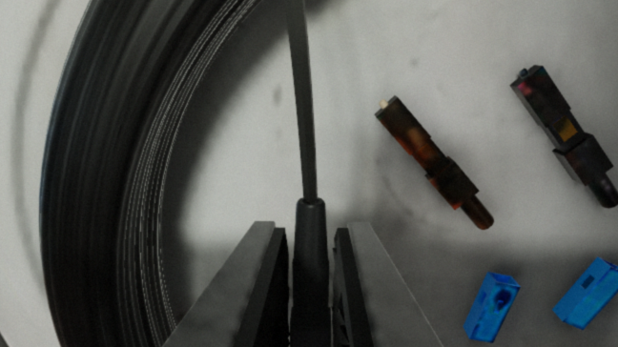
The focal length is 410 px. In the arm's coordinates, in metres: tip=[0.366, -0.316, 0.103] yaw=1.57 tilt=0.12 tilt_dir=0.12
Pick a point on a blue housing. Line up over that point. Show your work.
Blue housing: at (493, 317)
Going straight down, the gripper lands at: (312, 181)
Gap right in the image ≈ 0.067 m
Gap up in the image ≈ -0.050 m
Image right, in the arm's axes = (cos(yaw), sin(yaw)) = (cos(1.57), sin(1.57)) = (0.001, 1.000)
Image up, in the arm's axes = (-sin(yaw), cos(yaw)) = (-1.000, 0.001)
Move = gap right * image right + gap up * image up = 0.067 * (0.001, 1.000) + (-0.050) * (-1.000, 0.001) = (0.050, 0.067) m
Target = tip + move = (0.366, -0.316) + (0.050, 0.067) = (0.416, -0.249) m
Distance to move = sqrt(0.050^2 + 0.067^2) = 0.084 m
Lined up to begin with (within 0.02 m)? 0.084 >= 0.02, so no
